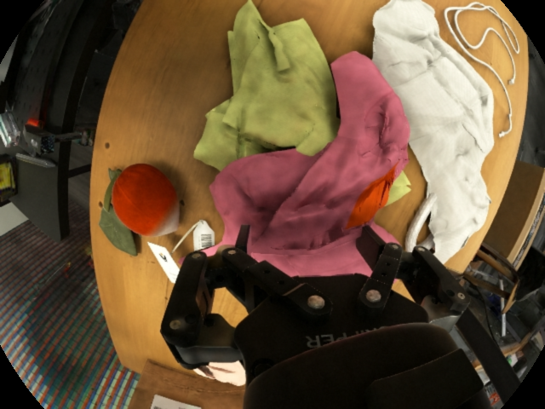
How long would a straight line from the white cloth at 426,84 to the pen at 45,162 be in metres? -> 0.431 meters
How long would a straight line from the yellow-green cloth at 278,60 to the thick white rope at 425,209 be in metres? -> 0.215 meters
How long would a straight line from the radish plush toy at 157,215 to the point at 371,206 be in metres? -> 0.175 meters
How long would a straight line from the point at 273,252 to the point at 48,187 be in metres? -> 0.315 meters
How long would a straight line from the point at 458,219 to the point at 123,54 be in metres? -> 0.423 meters
